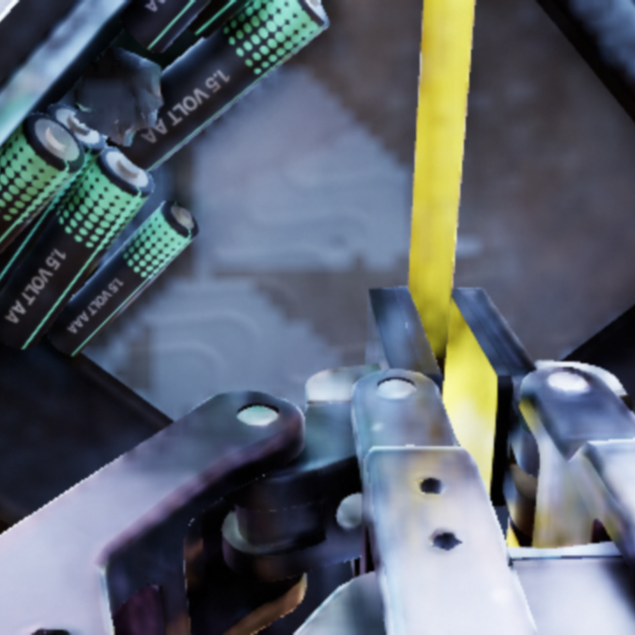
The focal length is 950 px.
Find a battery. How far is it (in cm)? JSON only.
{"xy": [29, 313], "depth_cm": 21.8}
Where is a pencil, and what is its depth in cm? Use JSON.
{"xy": [431, 291], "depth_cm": 15.8}
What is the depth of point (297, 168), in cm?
21.8
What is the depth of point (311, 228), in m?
0.23
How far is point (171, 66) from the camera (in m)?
0.20
